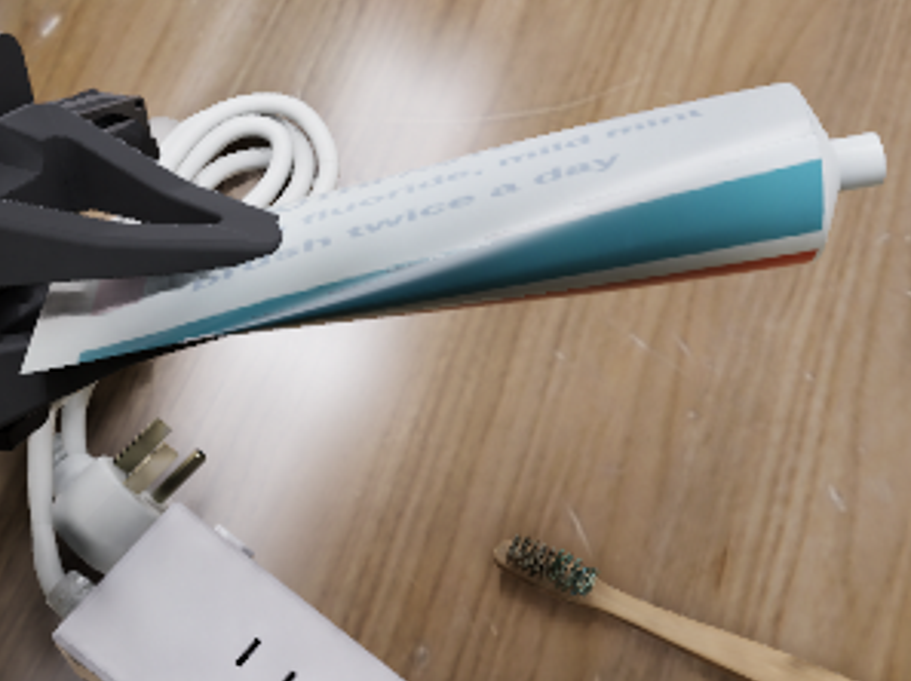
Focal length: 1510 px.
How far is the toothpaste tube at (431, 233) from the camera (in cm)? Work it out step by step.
Real span ≈ 17.2 cm
Endpoints: (46, 298), (882, 158)
Span in the image = √((882 − 46)² + (298 − 158)²) = 848 px
Depth = focal length × real span / span in the image = 1510 × 17.2 / 848 = 30.6 cm
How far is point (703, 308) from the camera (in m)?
0.517
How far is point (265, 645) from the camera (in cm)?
39.7
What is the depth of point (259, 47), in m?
0.520
